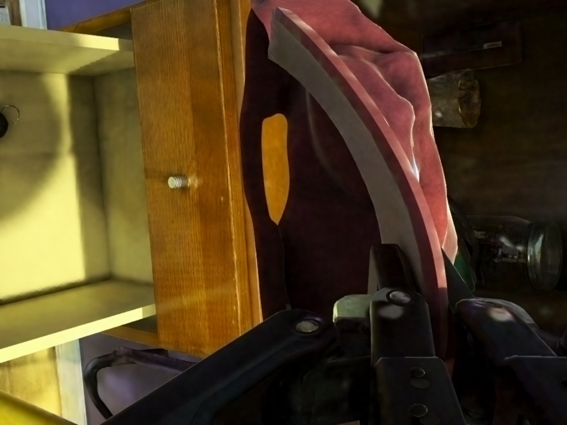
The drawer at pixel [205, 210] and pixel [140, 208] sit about nine inches from each other.
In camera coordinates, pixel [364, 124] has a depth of five inches.
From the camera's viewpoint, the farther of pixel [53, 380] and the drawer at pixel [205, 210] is pixel [53, 380].
